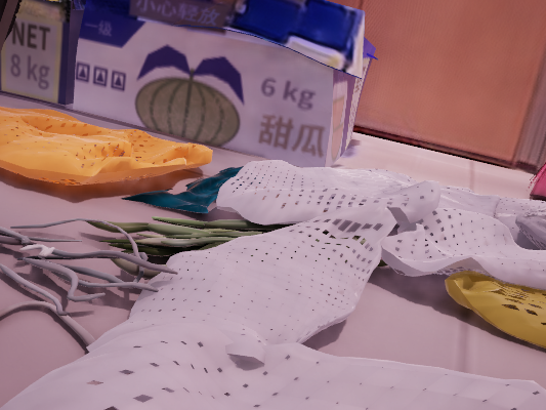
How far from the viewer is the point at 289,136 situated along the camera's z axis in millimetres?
967

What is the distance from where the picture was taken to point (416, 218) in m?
0.661

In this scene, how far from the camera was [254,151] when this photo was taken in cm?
98.5

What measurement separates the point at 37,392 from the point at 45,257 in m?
0.239

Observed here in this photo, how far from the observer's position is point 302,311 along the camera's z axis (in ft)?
1.420

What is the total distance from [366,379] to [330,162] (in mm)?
689

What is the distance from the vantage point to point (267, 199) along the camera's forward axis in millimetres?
614

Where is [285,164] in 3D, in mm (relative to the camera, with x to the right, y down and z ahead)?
(15, -51, 802)

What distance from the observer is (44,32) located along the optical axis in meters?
1.039

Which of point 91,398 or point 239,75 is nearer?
point 91,398

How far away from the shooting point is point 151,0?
0.971 m

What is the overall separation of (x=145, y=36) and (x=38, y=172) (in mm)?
417

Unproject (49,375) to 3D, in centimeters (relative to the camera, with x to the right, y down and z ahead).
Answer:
(-10.0, 7.7, 28.3)

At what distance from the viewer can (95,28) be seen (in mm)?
1007

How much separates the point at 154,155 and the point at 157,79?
0.828ft

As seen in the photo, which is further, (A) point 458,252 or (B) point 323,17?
(B) point 323,17
